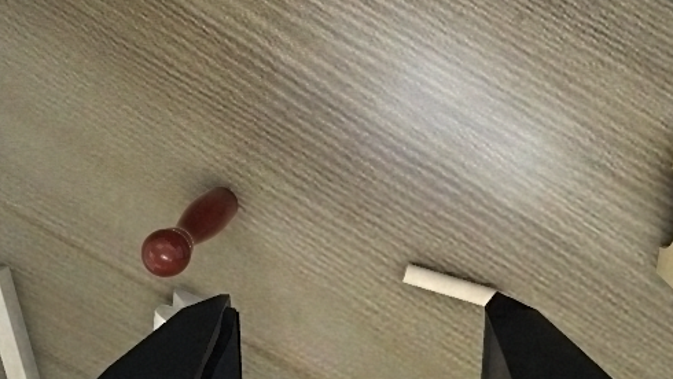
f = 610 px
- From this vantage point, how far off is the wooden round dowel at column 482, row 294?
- 275 mm
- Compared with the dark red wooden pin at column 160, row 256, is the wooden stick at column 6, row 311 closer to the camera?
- no
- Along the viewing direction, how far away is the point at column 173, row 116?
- 280 mm
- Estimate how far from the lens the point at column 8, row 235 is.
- 307 mm
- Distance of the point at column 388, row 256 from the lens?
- 285 mm
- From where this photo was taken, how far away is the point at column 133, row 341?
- 313 mm
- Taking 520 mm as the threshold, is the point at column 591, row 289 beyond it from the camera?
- no
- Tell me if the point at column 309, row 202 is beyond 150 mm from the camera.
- yes
